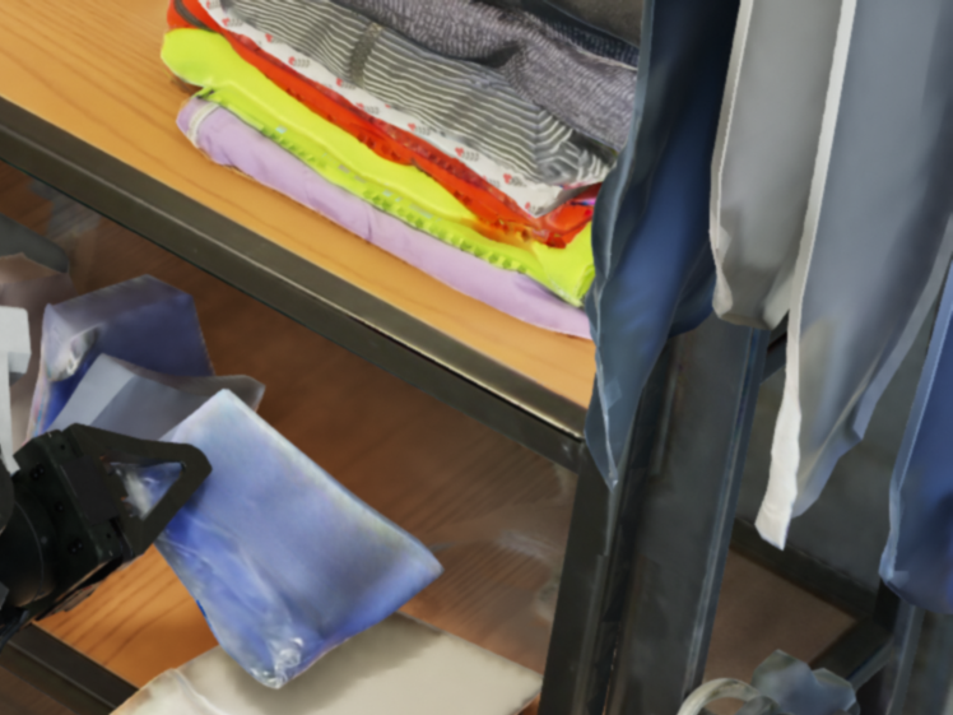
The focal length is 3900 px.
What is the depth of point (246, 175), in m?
1.771
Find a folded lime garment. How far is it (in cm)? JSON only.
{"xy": [215, 57], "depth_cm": 179.6}
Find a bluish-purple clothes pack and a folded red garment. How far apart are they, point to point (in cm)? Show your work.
Bluish-purple clothes pack: pixel (311, 566), depth ~ 182.2 cm
Folded red garment: pixel (342, 110), depth ~ 175.1 cm
Difference in the image plane ~ 20.9 cm
Depth difference = 182.2 - 175.1 = 7.1 cm
Straight-line distance = sqrt(difference in the image plane**2 + depth difference**2) = sqrt(20.9**2 + 7.1**2) = 22.1 cm
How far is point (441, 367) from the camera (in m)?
1.673
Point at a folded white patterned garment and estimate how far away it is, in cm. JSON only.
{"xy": [540, 196], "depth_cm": 168.7}
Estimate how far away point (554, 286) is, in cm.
170.0
